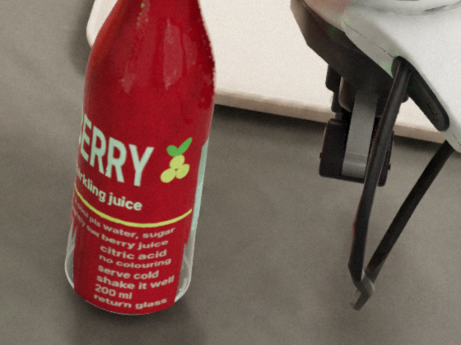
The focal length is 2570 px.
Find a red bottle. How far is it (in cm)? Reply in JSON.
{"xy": [121, 220], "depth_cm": 103.3}
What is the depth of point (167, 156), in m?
1.012
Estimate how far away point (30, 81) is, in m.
1.186
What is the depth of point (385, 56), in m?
0.923
